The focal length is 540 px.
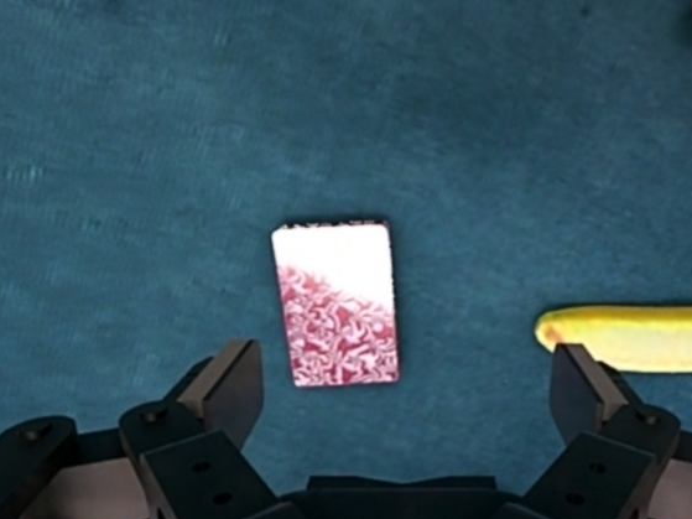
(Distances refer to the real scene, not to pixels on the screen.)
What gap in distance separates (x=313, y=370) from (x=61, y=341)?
147 mm

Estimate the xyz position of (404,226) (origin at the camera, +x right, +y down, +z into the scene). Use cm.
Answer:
(3.4, -1.7, 29.4)

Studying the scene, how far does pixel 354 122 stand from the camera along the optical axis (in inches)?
11.20

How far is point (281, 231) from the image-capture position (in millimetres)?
287

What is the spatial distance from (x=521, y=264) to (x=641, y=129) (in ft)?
0.304

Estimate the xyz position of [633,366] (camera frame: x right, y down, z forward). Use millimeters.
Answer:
(157, 58, 269)

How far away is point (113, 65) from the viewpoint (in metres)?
0.295

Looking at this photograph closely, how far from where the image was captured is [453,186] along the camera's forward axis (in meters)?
0.285

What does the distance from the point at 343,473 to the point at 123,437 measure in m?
0.258

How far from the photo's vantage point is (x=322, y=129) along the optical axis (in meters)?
0.288

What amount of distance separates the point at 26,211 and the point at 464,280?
9.30 inches

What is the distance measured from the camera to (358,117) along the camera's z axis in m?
0.284

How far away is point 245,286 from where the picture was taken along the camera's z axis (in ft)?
1.033

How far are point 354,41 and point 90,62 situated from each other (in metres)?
0.129

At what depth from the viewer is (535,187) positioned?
0.279 metres

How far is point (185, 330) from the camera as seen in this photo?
1.071 feet

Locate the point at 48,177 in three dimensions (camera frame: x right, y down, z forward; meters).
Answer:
(-0.150, -0.041, 0.315)

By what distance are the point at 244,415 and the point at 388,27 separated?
20.6 cm
